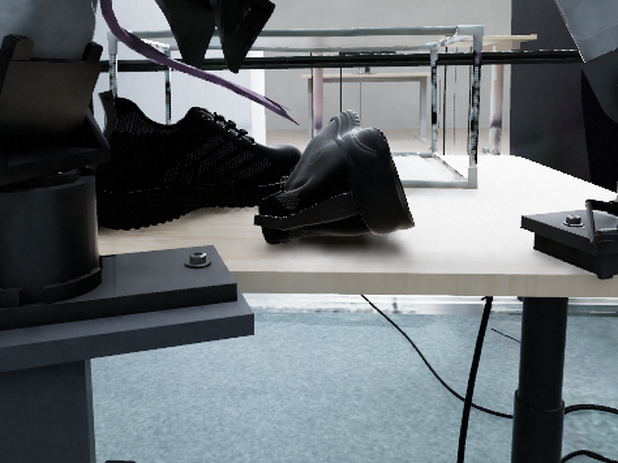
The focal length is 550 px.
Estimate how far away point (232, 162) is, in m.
0.574
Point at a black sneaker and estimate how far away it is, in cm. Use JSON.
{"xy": [342, 163], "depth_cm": 43.8}
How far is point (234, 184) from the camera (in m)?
0.576
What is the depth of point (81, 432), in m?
0.292
